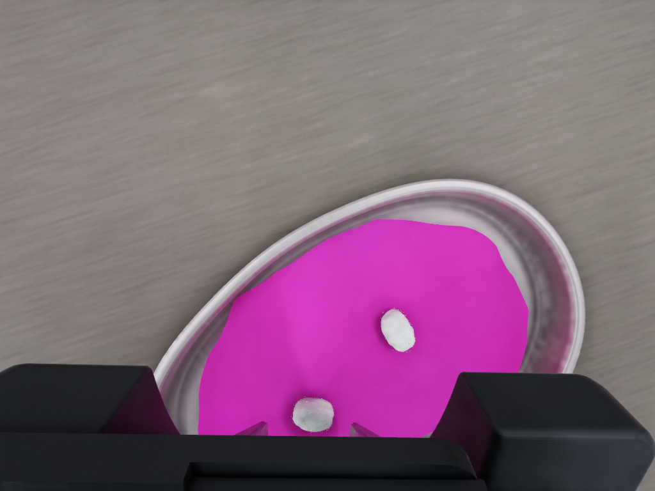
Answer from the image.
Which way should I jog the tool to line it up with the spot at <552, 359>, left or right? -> right
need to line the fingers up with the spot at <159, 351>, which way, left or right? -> left
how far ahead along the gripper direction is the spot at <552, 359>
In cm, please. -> 1.7 centimetres
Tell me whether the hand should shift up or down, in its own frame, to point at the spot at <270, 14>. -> up
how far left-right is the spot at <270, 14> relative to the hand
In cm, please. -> 1.6 centimetres left
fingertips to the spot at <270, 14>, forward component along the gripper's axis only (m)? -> 0.078 metres
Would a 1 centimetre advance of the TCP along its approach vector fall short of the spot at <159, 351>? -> yes
